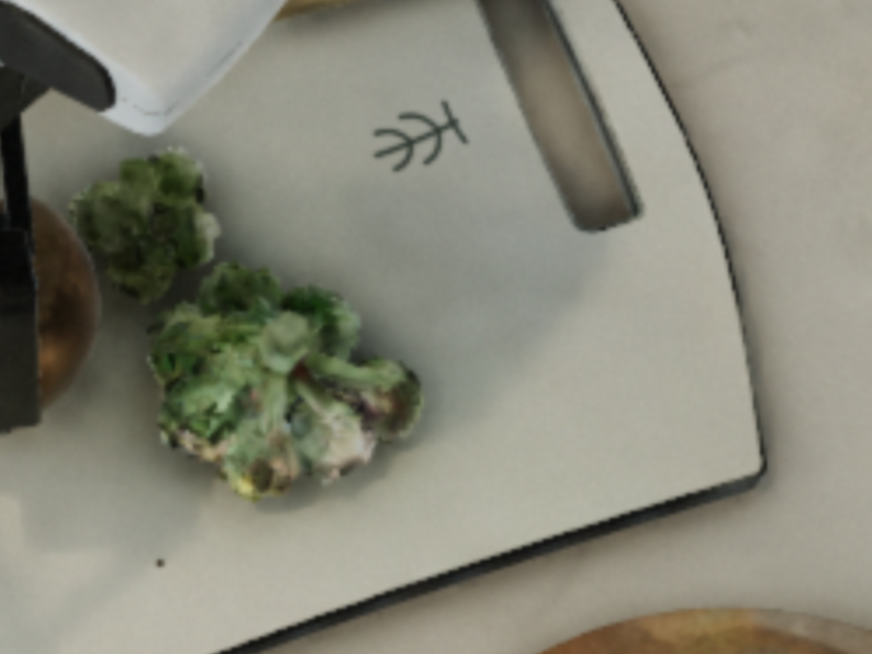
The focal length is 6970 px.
Range to the broccoli floret at [253, 365]? (in metres) -> 1.61
Verify: width of the broccoli floret at [253, 365] > 0.083 m? Answer yes or no. -> No.
